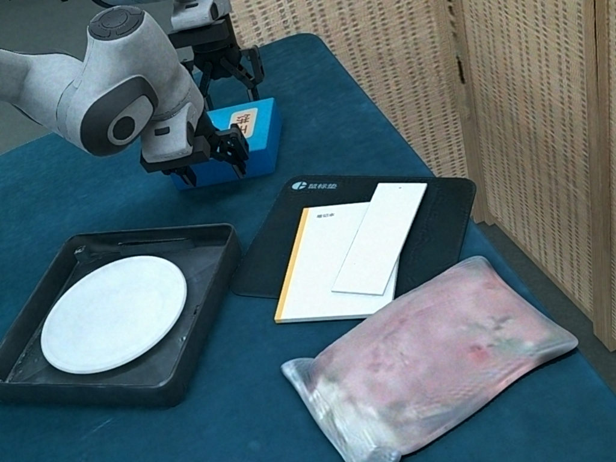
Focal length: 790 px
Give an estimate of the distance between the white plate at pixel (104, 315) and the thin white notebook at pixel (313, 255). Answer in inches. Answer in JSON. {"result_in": 11.8}
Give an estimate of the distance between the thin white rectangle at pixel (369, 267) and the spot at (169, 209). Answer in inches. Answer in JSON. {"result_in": 15.4}
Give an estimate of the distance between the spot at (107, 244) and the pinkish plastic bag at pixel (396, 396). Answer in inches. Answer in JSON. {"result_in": 21.6}
